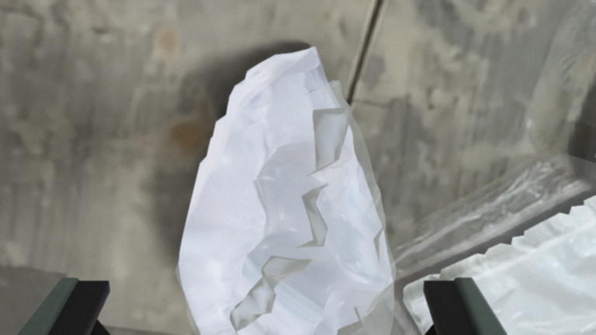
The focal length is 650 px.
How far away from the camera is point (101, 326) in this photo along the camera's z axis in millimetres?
163

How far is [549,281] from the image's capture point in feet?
1.313

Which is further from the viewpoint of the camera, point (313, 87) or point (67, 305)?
point (313, 87)

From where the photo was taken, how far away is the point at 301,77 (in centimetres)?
31.8

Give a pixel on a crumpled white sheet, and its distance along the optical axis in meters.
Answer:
[277, 251], 0.275 meters

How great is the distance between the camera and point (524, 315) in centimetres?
40.8

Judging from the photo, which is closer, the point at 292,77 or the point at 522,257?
the point at 292,77

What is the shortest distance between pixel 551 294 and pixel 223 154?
25.0 centimetres

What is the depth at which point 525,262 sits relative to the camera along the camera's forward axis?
15.42 inches

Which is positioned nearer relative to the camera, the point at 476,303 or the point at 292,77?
the point at 476,303

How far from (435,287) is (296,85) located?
0.172m

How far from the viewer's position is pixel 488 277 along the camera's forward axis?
392mm

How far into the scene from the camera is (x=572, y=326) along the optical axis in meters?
0.416

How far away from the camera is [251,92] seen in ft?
0.924

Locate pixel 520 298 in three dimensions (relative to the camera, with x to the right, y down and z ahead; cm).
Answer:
(13.7, 8.1, 40.3)

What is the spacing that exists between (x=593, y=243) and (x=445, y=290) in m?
0.277

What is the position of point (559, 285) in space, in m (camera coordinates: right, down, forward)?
(0.161, 0.073, 0.403)
